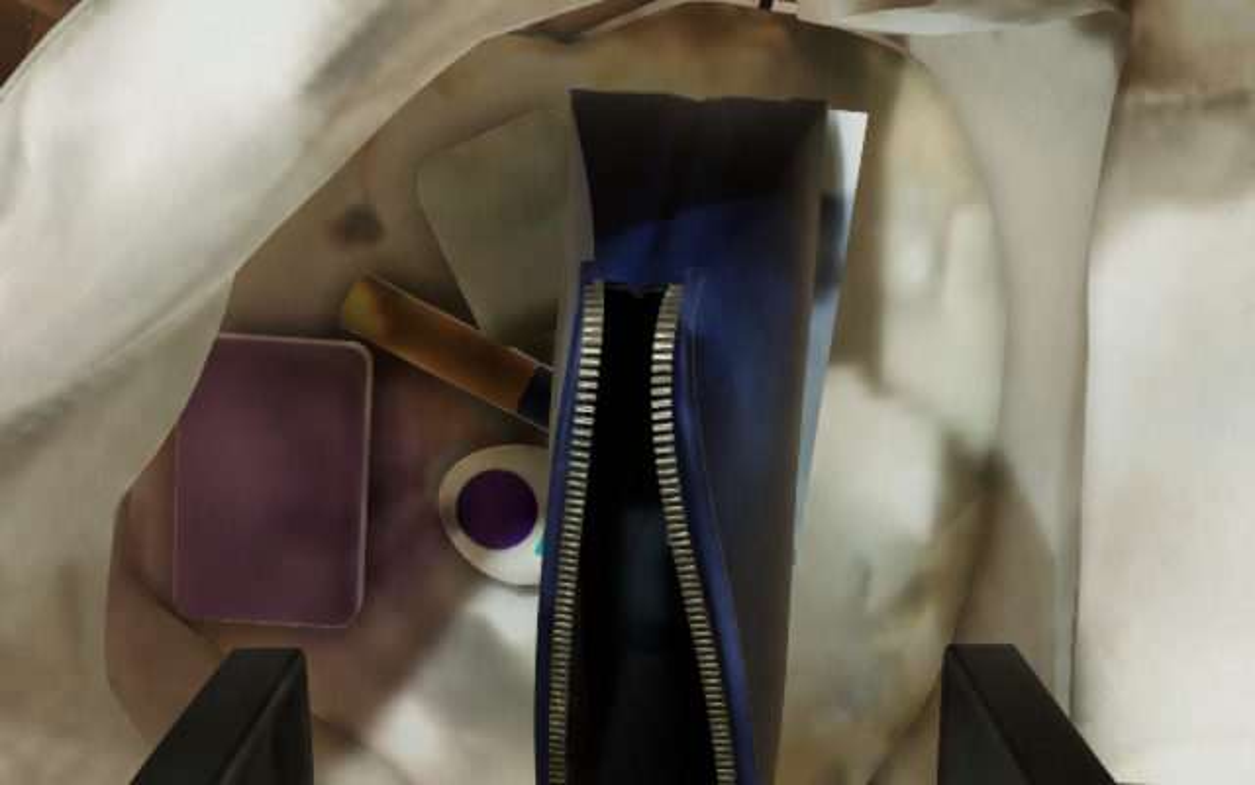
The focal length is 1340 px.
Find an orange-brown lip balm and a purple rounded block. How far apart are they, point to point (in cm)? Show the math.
Orange-brown lip balm: at (438, 344), depth ≈ 35.6 cm
Purple rounded block: at (299, 495), depth ≈ 35.7 cm
Difference in the image plane ≈ 5.5 cm
Depth difference = 35.7 - 35.6 = 0.1 cm
Total distance = √(difference in the image plane² + depth difference²) = √(5.5² + 0.1²) = 5.5 cm
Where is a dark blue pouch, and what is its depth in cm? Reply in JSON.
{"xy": [693, 187], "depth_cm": 24.4}
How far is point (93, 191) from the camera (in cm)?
15.3
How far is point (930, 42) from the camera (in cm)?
35.3
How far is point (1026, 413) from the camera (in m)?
0.36
